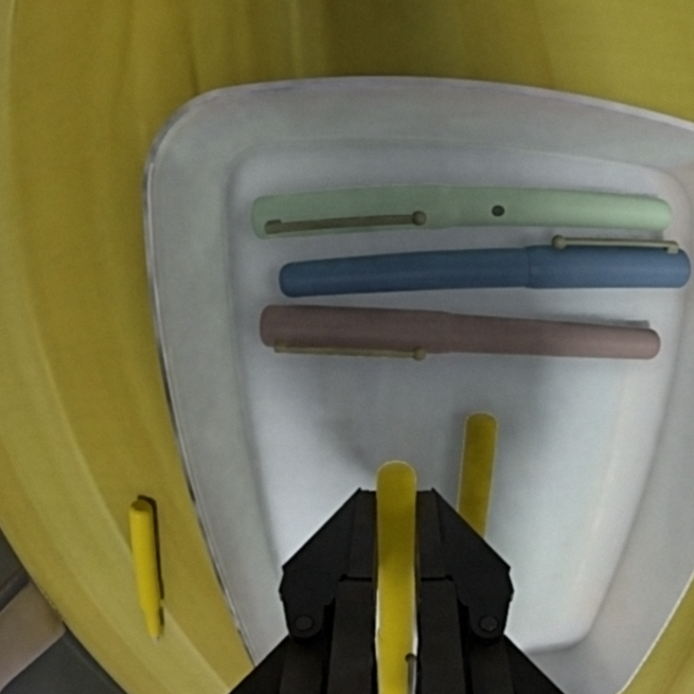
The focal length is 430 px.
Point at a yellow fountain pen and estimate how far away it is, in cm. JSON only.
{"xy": [480, 457], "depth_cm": 14.7}
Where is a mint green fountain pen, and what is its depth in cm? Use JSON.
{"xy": [552, 209], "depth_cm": 12.1}
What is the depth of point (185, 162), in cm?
10.2
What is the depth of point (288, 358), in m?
0.150
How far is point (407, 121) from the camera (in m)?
0.107
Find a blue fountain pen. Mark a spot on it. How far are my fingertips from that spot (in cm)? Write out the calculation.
Where the fingertips would meet: at (396, 526), depth ≈ 13.0 cm
Blue fountain pen: at (515, 266), depth ≈ 12.6 cm
Ahead = object depth - fingertip depth = 12.6 - 13.0 = -0.4 cm
Right of the fingertips ≈ 3.6 cm
Down from the fingertips ≈ -8.2 cm
Straight-line distance = √(ahead² + right² + down²) = √((-0.4)² + 3.6² + (-8.2)²) = 9.0 cm
